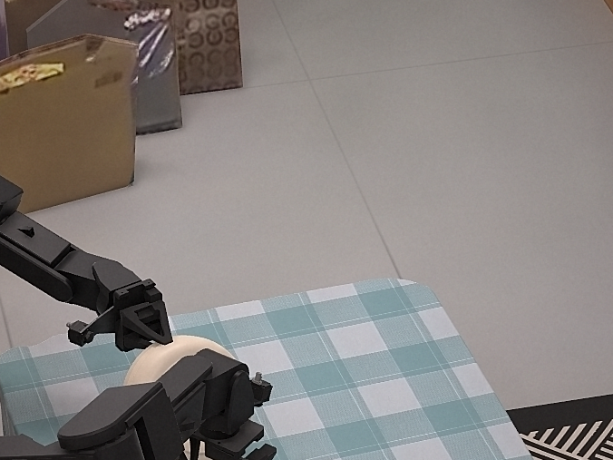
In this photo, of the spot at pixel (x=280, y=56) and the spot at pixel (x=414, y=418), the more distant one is the spot at pixel (x=280, y=56).
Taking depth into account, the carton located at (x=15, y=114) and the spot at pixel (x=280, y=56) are 2.6 ft apart.
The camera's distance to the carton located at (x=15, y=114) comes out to 16.7 ft.
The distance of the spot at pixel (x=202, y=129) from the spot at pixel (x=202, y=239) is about 1.3 ft.
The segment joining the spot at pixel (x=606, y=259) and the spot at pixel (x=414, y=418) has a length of 4.0 ft.
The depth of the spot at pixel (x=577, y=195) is 17.2 ft.
